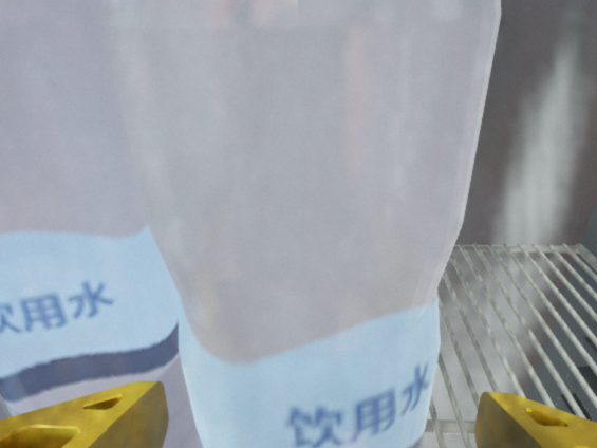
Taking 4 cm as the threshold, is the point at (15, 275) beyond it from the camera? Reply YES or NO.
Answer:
YES.
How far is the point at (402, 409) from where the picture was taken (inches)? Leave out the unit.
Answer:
2.8
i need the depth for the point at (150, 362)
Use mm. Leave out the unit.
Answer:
115
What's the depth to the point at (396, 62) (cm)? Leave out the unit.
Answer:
3.9
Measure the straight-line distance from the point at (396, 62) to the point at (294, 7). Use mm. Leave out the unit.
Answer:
11
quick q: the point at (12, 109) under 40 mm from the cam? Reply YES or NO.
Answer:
NO.
